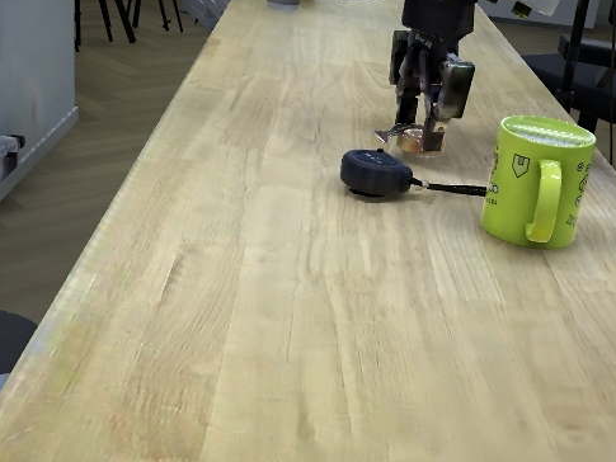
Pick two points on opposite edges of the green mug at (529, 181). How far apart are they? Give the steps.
Real size ≈ 8.2 cm
Endpoints: (490, 173), (584, 192)
Size in pixels = √((584 − 490)² + (192 − 173)²) = 96 px
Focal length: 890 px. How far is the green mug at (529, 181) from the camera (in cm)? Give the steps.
Distance from the camera = focal length × real size ÷ size in pixels = 890 × 8.2 ÷ 96 = 76.0 cm
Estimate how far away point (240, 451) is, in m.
0.486
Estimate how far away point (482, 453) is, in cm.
50.9
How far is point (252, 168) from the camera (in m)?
0.881
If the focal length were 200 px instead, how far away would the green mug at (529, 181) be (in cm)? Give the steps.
Distance from the camera = focal length × real size ÷ size in pixels = 200 × 8.2 ÷ 96 = 17.1 cm
